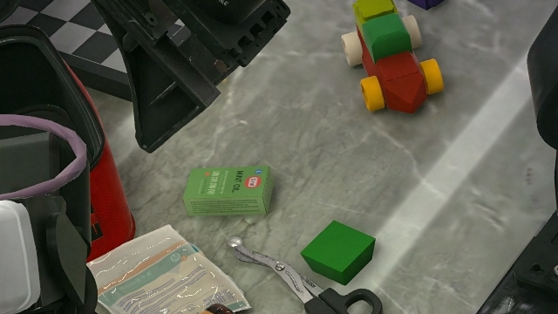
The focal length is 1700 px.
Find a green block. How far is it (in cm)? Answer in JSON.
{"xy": [340, 263], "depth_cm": 121.8}
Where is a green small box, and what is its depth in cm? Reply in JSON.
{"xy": [237, 185], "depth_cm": 130.6}
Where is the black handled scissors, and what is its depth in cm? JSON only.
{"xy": [326, 309], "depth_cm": 120.5}
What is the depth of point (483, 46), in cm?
139.9
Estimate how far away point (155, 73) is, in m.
1.089
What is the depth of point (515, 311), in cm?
117.4
